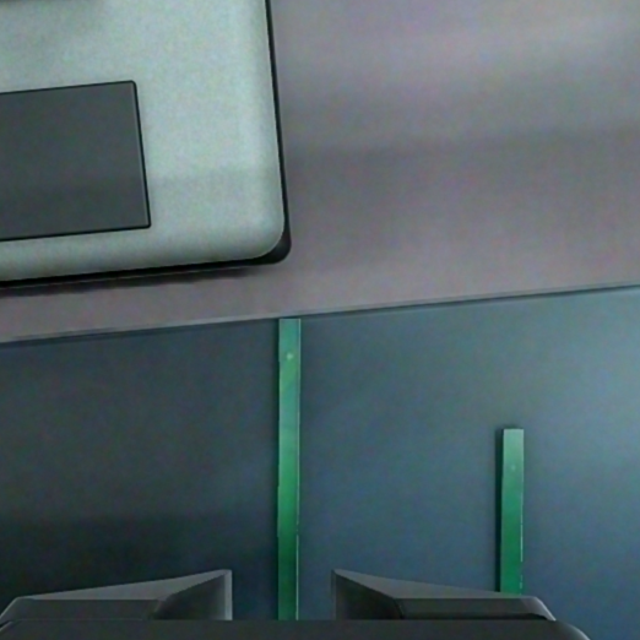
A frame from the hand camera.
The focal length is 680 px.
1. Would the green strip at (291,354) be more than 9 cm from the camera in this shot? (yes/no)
Yes.
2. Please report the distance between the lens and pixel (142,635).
7.2 cm.
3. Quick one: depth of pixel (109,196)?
69.3 cm.
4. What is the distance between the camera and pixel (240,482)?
16.9 cm.
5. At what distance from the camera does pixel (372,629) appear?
7.5 cm.
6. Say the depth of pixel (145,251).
71.3 cm.
